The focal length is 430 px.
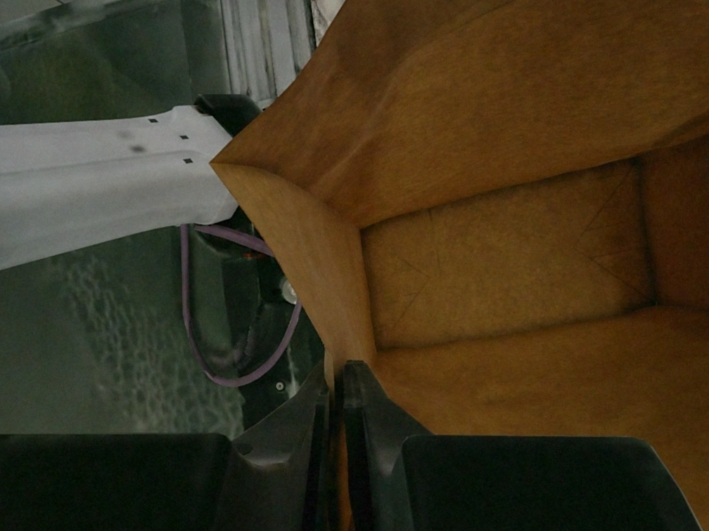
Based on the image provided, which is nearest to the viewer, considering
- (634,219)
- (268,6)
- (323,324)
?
(323,324)

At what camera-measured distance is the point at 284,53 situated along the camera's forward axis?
43.8cm

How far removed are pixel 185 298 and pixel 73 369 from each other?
0.169m

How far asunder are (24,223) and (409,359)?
290mm

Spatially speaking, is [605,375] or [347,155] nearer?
[347,155]

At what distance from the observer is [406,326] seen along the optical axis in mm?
398

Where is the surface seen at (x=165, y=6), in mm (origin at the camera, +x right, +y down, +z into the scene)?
(-203, -278, 463)

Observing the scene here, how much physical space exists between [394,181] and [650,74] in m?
0.148

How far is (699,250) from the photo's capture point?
301mm

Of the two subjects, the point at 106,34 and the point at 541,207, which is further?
the point at 106,34

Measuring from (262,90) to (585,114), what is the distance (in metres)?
0.317

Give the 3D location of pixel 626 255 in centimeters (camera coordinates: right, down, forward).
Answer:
(23.1, -0.9, 36.5)

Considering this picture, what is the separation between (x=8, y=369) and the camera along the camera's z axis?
1.640 ft

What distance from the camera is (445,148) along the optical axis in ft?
0.888

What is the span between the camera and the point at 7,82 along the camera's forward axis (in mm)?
505

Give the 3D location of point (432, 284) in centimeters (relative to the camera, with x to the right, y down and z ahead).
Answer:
(7.2, 1.7, 39.3)

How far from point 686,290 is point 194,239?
0.439m

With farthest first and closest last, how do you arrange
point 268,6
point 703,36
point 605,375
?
point 268,6 → point 605,375 → point 703,36

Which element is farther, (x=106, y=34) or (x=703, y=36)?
(x=106, y=34)

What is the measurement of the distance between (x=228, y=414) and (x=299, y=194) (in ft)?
1.123

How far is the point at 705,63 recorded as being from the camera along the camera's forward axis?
0.191 metres

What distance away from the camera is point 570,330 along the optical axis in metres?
0.363

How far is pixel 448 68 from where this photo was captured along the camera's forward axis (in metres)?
0.179
